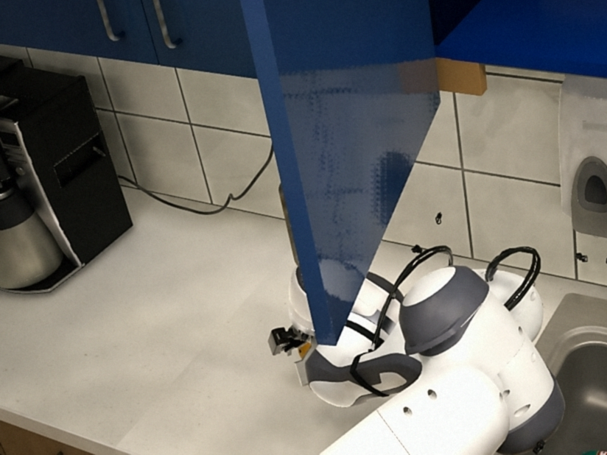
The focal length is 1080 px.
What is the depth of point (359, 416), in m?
1.72
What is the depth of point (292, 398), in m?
1.78
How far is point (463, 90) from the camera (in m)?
1.36
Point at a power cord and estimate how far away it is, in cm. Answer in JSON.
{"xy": [232, 198], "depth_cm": 212.5}
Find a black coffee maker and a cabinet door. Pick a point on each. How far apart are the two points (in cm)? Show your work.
Black coffee maker: pixel (84, 172), depth ≈ 211.4 cm
Cabinet door: pixel (363, 91), depth ≈ 106.6 cm
Difference across the image ≈ 56.6 cm
Depth difference = 211.4 - 106.6 = 104.8 cm
Straight-line distance = sqrt(difference across the image^2 + depth difference^2) = sqrt(56.6^2 + 104.8^2) = 119.1 cm
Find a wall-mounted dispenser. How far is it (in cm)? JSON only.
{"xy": [599, 199], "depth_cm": 166.1}
